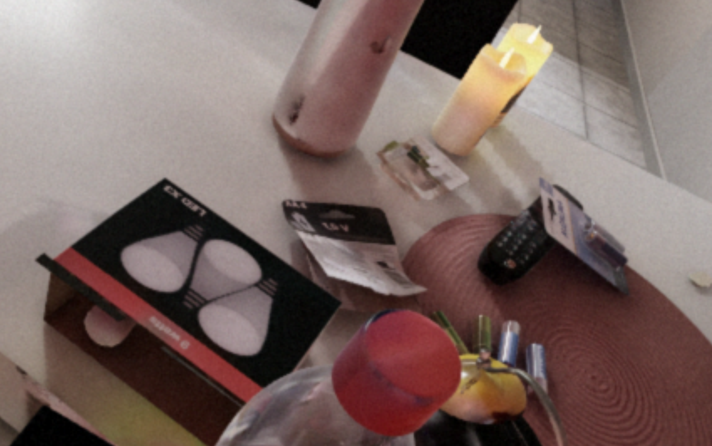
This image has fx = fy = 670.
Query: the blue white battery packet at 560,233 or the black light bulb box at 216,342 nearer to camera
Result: black light bulb box
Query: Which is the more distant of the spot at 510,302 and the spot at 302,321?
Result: spot at 510,302
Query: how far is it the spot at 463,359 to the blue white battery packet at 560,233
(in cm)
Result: 33.7
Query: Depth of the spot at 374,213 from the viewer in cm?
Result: 60.0
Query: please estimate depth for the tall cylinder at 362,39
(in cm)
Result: 56.8
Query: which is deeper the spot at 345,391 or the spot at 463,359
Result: spot at 463,359
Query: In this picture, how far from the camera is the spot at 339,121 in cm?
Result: 62.0
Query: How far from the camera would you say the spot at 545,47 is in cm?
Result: 78.4
